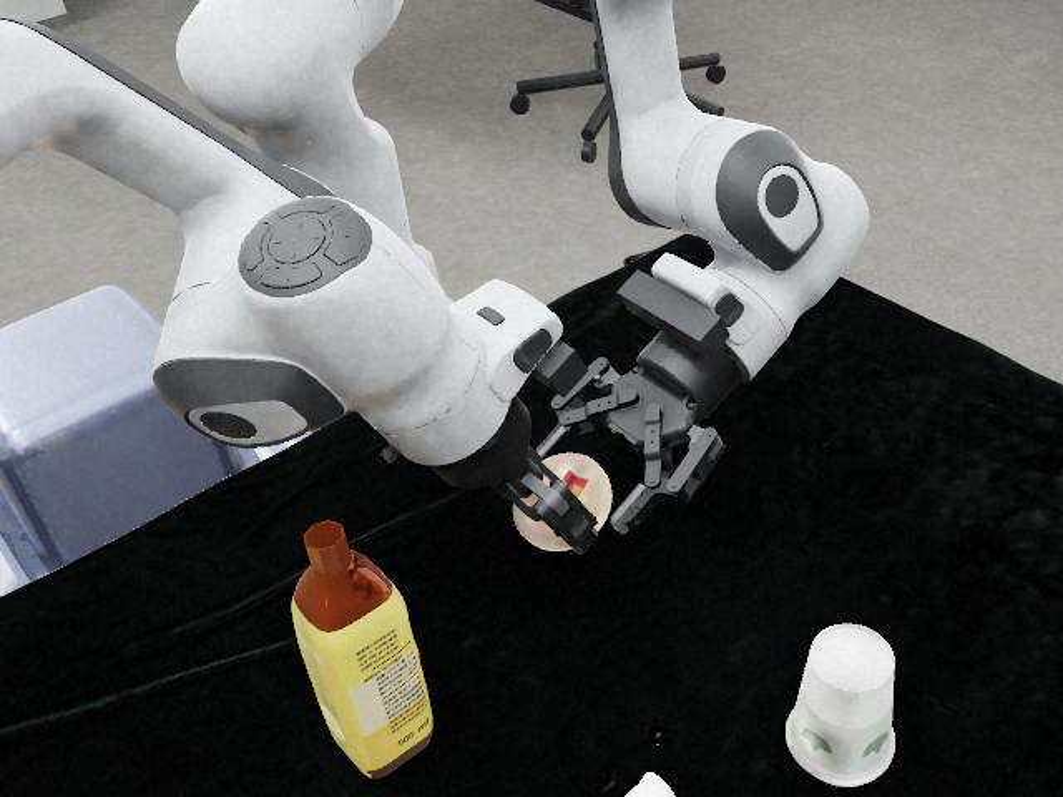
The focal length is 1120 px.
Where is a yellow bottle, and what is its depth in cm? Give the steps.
Pixel: (364, 703)
Endpoints: (305, 664), (411, 629)
Size in the image = √((411 - 305)² + (664 - 629)²) = 112 px
True size ≈ 7.0 cm
Distance from the camera = focal length × true size / size in the image = 1120 × 7.0 / 112 = 70.0 cm
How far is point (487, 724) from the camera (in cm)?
79.0
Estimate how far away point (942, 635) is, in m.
0.838
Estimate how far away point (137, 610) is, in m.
0.881
